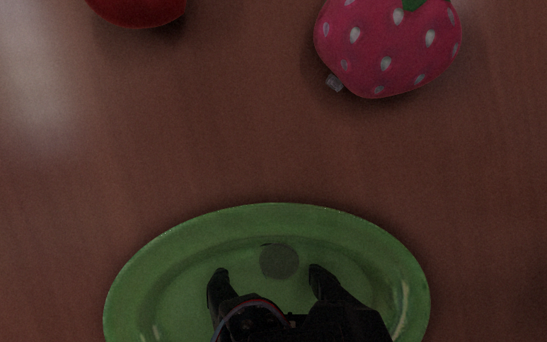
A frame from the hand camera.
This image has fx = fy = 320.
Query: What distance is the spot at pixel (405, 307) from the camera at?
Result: It's about 21.1 centimetres away.
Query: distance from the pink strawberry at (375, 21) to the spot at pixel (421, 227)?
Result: I get 13.7 centimetres.
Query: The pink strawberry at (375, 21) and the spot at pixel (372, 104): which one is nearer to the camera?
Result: Looks like the pink strawberry at (375, 21).
